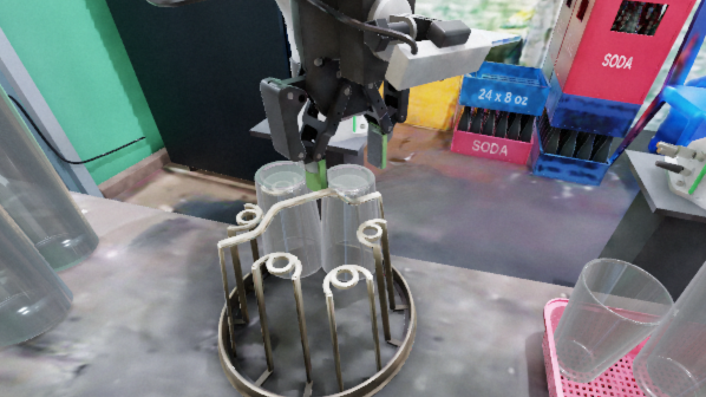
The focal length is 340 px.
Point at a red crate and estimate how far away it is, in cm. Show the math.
Position in the image: (601, 66)
Opposite edges: (565, 34), (670, 51)
Span in pixels = sqrt((670 - 565)^2 + (51 - 34)^2) = 106 px
Physical span ≈ 43.3 cm
Depth = focal length * physical span / span in pixels = 340 * 43.3 / 106 = 138.9 cm
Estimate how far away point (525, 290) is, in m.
0.452
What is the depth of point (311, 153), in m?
0.289
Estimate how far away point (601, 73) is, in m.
1.327
